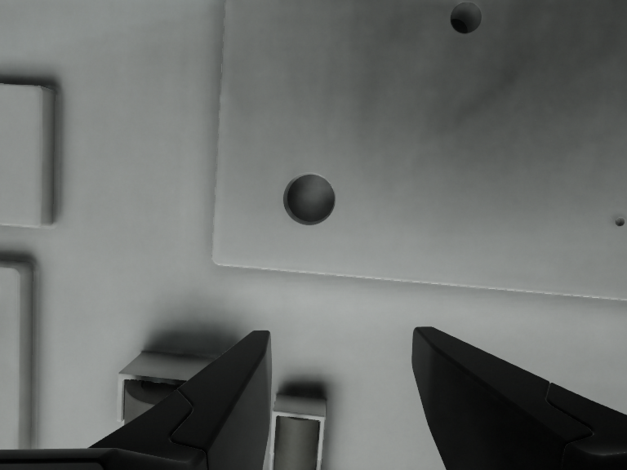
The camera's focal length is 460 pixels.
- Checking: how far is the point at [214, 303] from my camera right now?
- 17 centimetres
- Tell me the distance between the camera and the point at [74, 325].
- 17 centimetres
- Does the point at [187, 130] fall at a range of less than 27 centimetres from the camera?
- Yes
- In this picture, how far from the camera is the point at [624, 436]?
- 6 centimetres
